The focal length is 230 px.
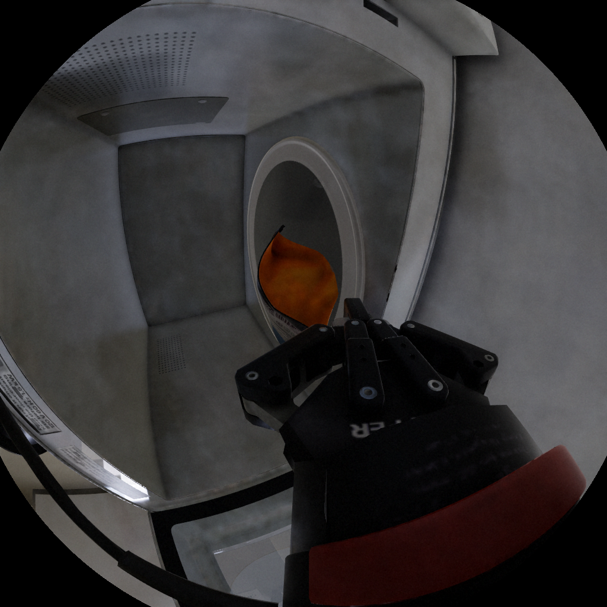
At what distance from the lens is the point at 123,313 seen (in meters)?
0.251

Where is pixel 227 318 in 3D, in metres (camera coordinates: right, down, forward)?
(-0.151, 0.029, 0.450)

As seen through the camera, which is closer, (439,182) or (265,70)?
(265,70)

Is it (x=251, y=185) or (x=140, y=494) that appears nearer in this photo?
(x=140, y=494)

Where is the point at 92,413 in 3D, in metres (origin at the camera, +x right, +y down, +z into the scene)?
(-0.150, 0.078, 0.105)

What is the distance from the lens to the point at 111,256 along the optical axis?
226 millimetres

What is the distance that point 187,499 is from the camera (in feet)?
0.568

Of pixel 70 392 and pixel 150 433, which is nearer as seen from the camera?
pixel 70 392

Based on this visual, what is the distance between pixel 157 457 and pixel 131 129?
0.383 metres

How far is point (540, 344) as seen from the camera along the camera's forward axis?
9.6cm

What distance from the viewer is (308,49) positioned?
0.213 ft

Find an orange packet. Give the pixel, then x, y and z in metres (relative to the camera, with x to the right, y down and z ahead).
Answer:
(290, 284), at (-0.011, -0.016, 0.199)

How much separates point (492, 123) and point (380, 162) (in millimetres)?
93

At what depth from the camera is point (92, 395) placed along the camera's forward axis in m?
0.114

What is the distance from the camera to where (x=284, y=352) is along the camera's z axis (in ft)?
0.335

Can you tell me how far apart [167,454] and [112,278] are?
22.6 centimetres

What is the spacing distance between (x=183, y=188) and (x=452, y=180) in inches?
14.81

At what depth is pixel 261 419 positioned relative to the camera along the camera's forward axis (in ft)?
0.294
